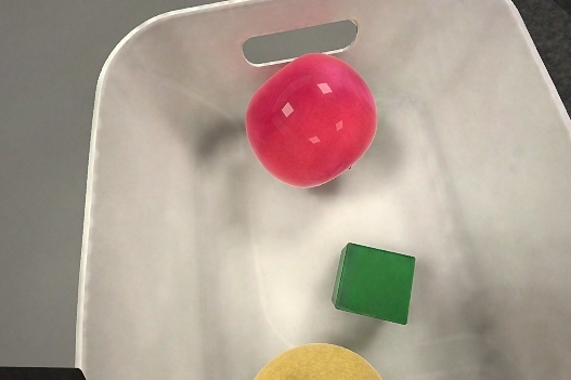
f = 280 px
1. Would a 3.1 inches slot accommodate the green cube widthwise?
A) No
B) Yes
B
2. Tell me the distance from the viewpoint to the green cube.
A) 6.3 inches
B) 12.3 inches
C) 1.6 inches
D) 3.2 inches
A
